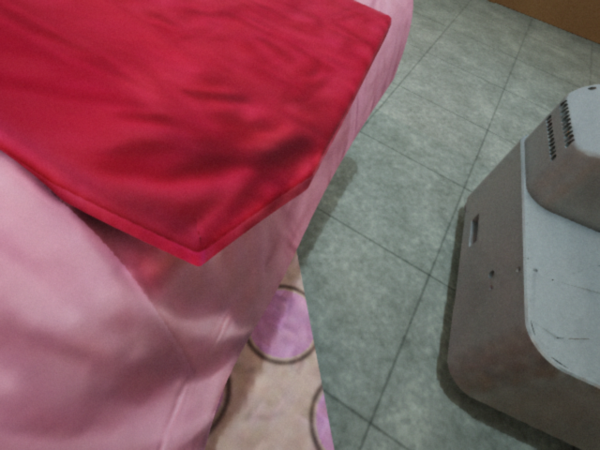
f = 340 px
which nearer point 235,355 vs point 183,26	Point 183,26
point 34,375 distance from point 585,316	0.59 meters
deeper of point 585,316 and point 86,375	Point 585,316
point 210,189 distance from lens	0.15 meters
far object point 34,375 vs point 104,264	Point 104,264
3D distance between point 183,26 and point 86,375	0.22 meters
